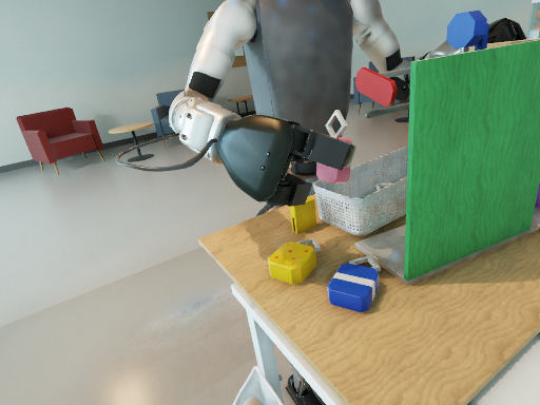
What's the z-distance of the blue block at (x=342, y=291) from the camera, in centimetres? Format: JSON Answer: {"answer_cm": 32.3}
Which is at less depth: the yellow clip at (x=306, y=222) or the yellow spotted block at (x=288, y=269)? Format: JSON Answer: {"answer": "yellow spotted block"}
What's the depth of the point at (x=424, y=252) in this frame, in centimetres? Format: JSON Answer: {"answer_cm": 34.0}
What is the distance between the point at (x=458, y=364) and the yellow spotted block at (x=288, y=269), measured point to point, in centimetres? Format: JSON Answer: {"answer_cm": 17.7}
How far is the point at (x=293, y=316) from me, looking through this camera, in centimetres? Format: JSON Answer: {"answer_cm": 32.8}
the depth at the point at (x=411, y=141), in centimetres? Format: JSON Answer: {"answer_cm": 28.7}
i need the depth for the point at (x=53, y=392)
Report lengths in centimetres. Format: JSON Answer: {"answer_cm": 120.4}
